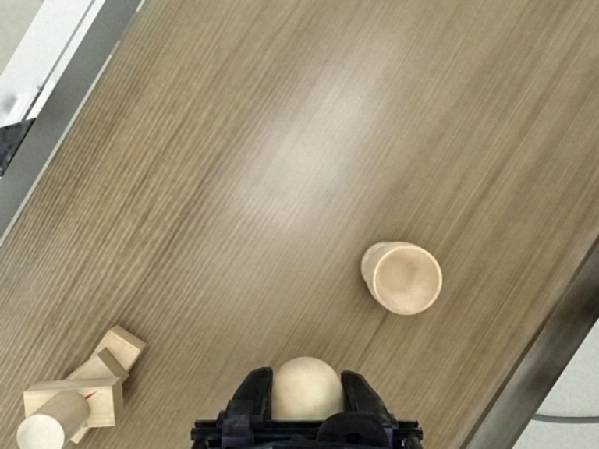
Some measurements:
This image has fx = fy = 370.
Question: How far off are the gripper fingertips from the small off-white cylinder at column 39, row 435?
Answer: About 17.0 cm.

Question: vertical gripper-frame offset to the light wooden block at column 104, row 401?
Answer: Down: 3.6 cm.

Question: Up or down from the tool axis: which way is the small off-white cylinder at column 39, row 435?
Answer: Down.

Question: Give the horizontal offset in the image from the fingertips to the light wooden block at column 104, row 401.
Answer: Left: 14.0 cm.

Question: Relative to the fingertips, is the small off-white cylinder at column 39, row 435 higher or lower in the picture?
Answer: Lower.

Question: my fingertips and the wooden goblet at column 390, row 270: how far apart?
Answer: About 10.8 cm.

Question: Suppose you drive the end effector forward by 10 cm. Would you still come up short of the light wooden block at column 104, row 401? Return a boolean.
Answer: False

